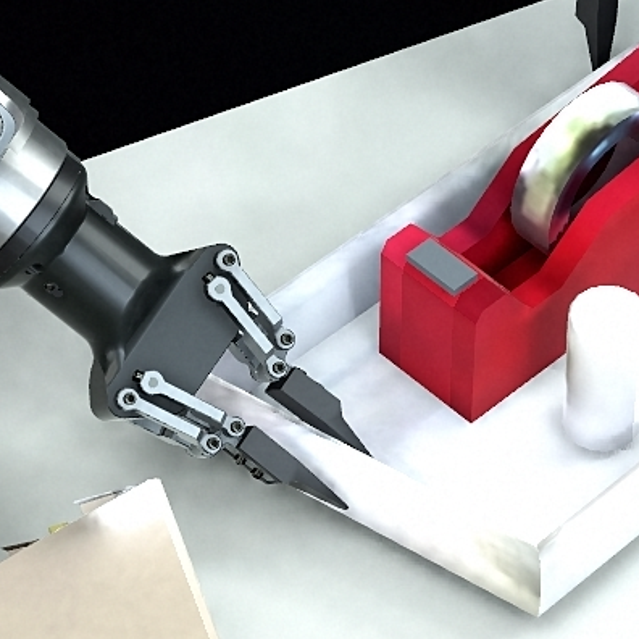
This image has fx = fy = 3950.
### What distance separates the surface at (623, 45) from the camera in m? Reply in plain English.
Roughly 1.98 m.

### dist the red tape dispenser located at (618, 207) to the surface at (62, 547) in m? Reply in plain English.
About 0.32 m apart.

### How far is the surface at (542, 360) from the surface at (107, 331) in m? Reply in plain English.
About 0.22 m.

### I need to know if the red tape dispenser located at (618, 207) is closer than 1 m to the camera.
no

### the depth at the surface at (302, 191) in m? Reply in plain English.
Roughly 1.92 m.

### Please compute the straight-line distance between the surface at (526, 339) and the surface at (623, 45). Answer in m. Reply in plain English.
Roughly 0.24 m in a straight line.

